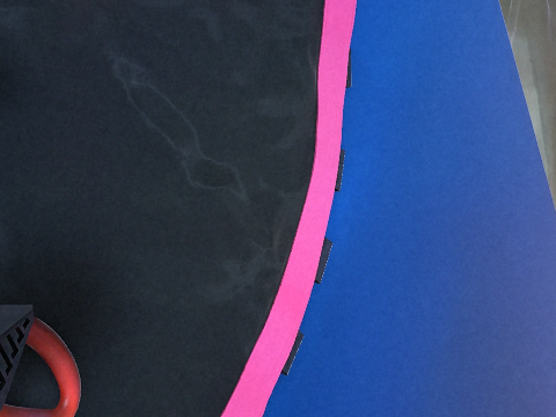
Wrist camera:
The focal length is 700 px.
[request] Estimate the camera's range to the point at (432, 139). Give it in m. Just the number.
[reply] 0.75
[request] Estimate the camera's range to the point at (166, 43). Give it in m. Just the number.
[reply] 0.42
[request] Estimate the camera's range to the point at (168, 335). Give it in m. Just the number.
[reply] 0.42
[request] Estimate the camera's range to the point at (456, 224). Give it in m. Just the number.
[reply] 0.81
